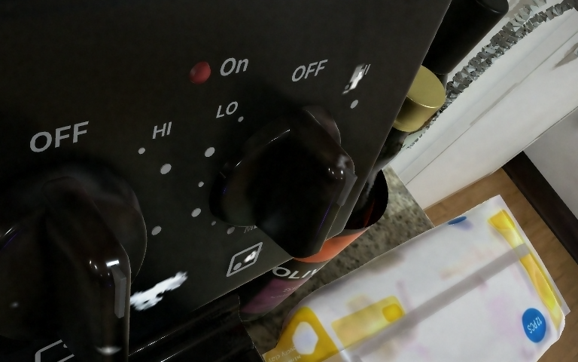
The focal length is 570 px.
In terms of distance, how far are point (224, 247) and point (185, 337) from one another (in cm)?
16.8

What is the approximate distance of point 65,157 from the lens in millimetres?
127

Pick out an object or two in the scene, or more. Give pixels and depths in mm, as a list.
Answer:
- stove knob [298, 180]: 176 mm

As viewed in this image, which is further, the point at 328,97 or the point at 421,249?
the point at 421,249

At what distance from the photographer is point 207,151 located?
0.524 ft

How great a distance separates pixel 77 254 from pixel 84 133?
2.7 centimetres

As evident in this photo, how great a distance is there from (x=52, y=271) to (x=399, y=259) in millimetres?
385

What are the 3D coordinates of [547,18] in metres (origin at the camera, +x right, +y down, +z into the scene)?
(0.248, -0.156, 0.552)

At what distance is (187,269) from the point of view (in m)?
0.198

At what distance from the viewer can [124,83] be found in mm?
124

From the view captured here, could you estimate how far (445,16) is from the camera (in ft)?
1.080

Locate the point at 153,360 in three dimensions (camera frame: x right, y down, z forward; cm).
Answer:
(-8.0, 10.6, 34.0)

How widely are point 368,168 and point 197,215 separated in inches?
3.65

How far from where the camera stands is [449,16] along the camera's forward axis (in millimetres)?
327

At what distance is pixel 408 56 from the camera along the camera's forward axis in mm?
202

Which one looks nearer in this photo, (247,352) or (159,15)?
(159,15)

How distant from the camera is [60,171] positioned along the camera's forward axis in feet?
0.407

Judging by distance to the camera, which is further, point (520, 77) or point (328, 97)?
point (520, 77)
